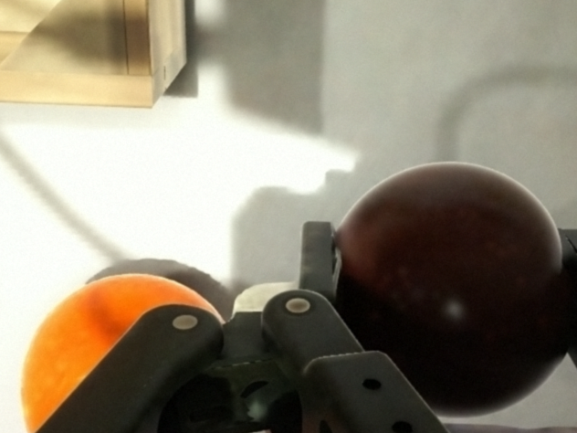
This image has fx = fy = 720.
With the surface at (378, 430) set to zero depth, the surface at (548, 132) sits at 15.4 centimetres.
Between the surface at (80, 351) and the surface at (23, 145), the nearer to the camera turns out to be the surface at (80, 351).
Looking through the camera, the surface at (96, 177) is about 25.2 centimetres away.
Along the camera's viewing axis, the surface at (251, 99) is 23.9 centimetres out.
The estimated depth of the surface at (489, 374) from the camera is 13.3 centimetres.
